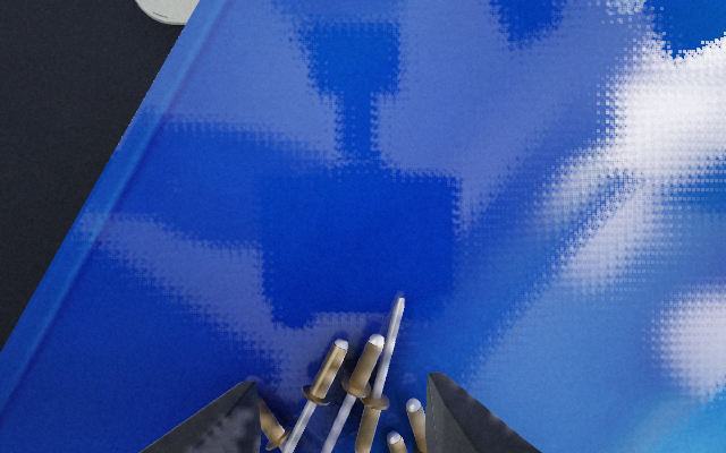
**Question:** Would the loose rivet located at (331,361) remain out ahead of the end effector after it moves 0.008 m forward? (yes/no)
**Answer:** Yes

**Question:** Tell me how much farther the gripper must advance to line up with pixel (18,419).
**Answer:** About 0.023 m

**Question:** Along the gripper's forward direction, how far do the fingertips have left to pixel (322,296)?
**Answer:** About 0.026 m

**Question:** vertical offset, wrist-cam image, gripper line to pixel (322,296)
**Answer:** 0.010 m up

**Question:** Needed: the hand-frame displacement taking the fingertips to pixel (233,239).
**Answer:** 0.026 m to the left; 0.025 m up; 0.027 m forward

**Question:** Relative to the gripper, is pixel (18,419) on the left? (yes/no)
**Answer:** Yes

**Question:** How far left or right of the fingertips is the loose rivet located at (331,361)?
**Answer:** 0.003 m to the left

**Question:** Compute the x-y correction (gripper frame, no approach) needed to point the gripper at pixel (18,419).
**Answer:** 0.086 m to the left; 0.024 m down

